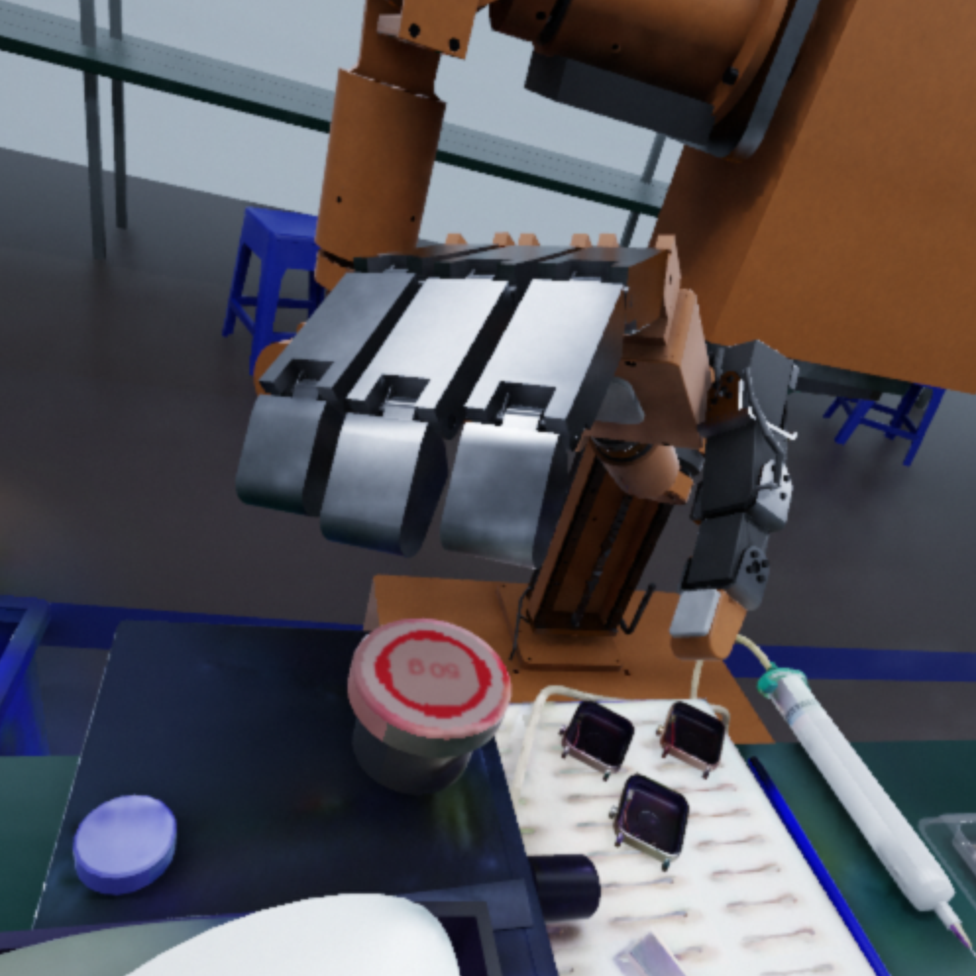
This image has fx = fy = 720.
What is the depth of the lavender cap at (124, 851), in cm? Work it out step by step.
Actual size ≈ 3.1 cm
Edges: (124, 797), (124, 893)
Size in pixels = 893 - 797 = 96 px
Distance from the camera = focal length * actual size / size in pixels = 720 * 3.1 / 96 = 23.2 cm
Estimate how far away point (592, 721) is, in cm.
43.8
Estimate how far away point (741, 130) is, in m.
0.488
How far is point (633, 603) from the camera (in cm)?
128.4
